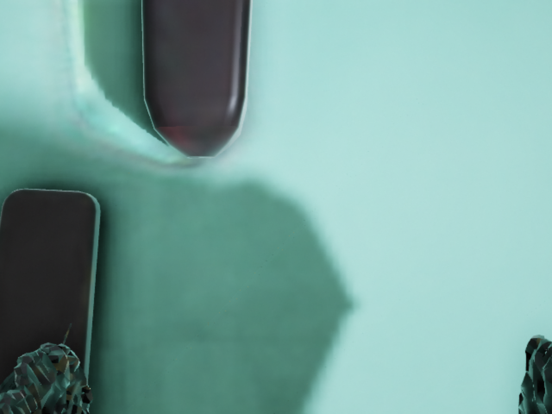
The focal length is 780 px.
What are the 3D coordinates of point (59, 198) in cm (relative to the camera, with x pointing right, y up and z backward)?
(-3.4, 0.1, -12.2)

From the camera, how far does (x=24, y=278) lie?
0.398ft

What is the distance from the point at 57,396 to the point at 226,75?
0.052 meters

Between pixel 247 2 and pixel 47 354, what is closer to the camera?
pixel 47 354

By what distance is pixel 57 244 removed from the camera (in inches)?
4.79

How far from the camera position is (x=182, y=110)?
11.7 cm

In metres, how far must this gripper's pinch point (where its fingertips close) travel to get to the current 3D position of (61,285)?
0.042

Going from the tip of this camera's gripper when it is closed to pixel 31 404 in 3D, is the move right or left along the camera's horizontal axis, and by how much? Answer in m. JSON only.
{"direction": "left", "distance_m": 0.029}

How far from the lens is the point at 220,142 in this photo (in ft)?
0.400

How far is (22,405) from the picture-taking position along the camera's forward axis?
0.083 m

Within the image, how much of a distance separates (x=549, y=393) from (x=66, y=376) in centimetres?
5.7

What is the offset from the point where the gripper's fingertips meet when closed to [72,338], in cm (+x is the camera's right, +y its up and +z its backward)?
(-3.4, 0.2, -1.9)

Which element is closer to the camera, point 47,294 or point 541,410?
point 541,410

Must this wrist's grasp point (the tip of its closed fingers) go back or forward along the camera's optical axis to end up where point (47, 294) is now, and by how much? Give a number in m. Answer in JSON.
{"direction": "forward", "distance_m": 0.020}

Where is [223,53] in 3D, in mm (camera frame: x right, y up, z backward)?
(-8, 23, -116)

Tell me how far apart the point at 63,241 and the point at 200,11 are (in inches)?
1.62

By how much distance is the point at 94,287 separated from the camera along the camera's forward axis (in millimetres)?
126

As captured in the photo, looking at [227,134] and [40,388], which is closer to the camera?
[40,388]

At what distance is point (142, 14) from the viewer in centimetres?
11.6

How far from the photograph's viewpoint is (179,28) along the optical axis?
0.115 meters

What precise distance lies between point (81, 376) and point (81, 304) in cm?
2.3

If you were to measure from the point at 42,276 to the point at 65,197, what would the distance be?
13 millimetres

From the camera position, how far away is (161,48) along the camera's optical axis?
115mm

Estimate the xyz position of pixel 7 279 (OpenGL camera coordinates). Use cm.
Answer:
(-4.2, -1.1, -12.1)
